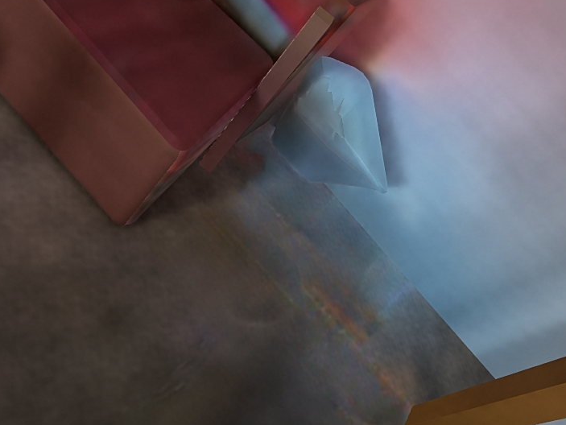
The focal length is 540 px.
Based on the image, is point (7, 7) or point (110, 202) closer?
point (7, 7)

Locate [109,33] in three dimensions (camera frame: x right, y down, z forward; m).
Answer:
(-0.204, -0.210, 0.634)

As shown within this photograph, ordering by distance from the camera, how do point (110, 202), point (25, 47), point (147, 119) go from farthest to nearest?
point (110, 202) → point (25, 47) → point (147, 119)

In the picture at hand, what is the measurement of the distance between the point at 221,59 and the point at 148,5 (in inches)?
4.45

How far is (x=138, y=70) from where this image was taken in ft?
2.076

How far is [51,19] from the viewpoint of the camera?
0.610 m

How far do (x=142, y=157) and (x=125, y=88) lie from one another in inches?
3.19

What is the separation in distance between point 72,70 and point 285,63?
0.868ft

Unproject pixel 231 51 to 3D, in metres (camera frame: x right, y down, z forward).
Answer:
(-0.071, -0.222, 0.748)

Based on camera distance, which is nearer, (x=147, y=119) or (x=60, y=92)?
(x=147, y=119)

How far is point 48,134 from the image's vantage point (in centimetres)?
71.9

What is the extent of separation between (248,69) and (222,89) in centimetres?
7.0

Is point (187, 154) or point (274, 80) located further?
point (274, 80)

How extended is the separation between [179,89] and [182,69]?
0.036m

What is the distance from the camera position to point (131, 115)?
616 mm

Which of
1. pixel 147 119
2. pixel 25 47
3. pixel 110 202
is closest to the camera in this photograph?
pixel 147 119

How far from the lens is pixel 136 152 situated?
64.3cm

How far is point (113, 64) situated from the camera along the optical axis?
615 mm

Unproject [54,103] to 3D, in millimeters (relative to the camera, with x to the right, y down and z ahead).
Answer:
(-288, -137, 680)

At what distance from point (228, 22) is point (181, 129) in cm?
23.5

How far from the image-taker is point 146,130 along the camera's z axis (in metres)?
0.616

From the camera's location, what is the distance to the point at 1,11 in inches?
25.50

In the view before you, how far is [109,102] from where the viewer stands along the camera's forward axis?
0.626 metres
